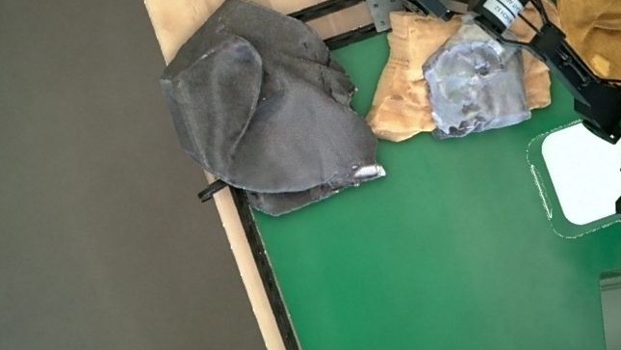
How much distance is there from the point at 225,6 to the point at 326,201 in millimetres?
340

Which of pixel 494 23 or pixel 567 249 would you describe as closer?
pixel 494 23

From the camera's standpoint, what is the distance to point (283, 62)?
443.9cm

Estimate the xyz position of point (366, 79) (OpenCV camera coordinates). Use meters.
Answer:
(0.087, -0.149, 4.503)

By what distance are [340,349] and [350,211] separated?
0.702ft

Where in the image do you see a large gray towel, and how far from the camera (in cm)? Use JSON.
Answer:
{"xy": [299, 138], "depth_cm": 444.0}

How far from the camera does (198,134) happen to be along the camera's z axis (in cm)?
443.5

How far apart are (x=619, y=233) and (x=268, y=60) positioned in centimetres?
60.9

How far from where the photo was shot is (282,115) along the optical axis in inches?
174.44

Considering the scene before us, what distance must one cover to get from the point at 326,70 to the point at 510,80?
28.2 cm

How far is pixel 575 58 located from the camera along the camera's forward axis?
414.0cm

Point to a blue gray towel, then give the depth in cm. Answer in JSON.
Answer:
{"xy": [464, 95], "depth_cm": 442.6}

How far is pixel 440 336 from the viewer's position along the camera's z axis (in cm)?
446.5

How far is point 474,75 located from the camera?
4.428 meters

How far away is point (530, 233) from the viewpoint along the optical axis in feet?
14.713

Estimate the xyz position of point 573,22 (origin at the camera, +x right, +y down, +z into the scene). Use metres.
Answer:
(0.408, -0.236, 4.485)

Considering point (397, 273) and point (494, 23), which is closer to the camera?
point (494, 23)

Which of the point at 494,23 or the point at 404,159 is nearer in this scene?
the point at 494,23

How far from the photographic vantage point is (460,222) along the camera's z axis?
4484 millimetres

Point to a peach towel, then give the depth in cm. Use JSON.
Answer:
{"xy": [413, 35], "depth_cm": 444.0}
